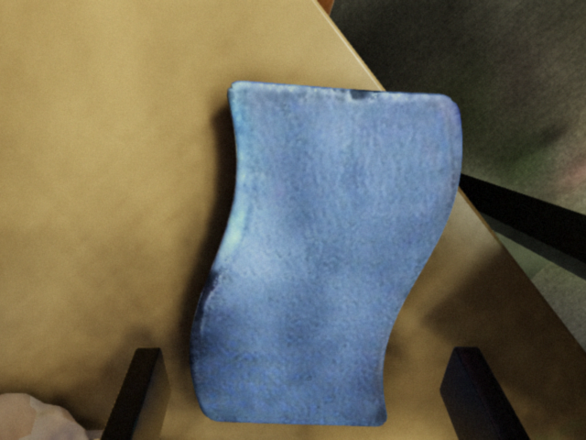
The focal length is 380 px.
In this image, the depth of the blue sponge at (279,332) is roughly 0.116 meters.
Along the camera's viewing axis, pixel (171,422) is 0.149 meters out.
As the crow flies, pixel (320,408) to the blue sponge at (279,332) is 0.031 meters.
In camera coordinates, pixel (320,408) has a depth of 0.125 meters.
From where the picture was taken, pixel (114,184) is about 0.123 meters away.
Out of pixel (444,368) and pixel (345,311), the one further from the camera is pixel (444,368).
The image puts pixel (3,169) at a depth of 0.120 meters.
